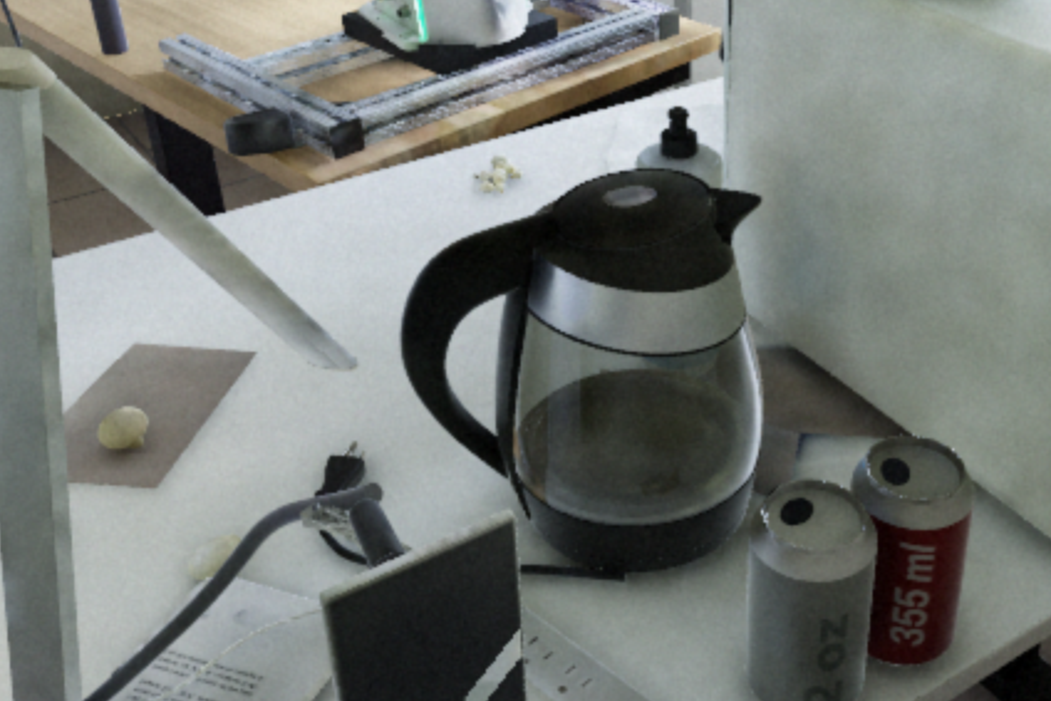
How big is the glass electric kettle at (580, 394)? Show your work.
True span ≈ 22.7 cm
Edge pixels: (578, 183), (583, 554)
Span in the image = sqrt((583 - 578)^2 + (554 - 183)^2) = 371 px
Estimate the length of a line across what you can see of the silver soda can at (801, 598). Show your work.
True span ≈ 6.5 cm
Edge pixels: (746, 596), (871, 602)
Span in the image = sqrt((871 - 746)^2 + (602 - 596)^2) = 125 px
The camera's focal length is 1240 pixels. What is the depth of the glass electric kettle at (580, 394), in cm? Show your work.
Distance from the camera = focal length * true span / span in the image = 1240 * 22.7 / 371 = 75.9 cm
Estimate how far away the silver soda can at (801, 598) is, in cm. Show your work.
Distance from the camera = focal length * true span / span in the image = 1240 * 6.5 / 125 = 64.5 cm
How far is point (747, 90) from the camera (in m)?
0.91
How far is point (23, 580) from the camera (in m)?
0.54
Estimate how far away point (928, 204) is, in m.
0.78
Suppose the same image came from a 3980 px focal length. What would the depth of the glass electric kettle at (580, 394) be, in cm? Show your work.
Distance from the camera = focal length * true span / span in the image = 3980 * 22.7 / 371 = 243.5 cm
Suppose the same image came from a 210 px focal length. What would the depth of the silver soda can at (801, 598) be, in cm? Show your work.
Distance from the camera = focal length * true span / span in the image = 210 * 6.5 / 125 = 10.9 cm
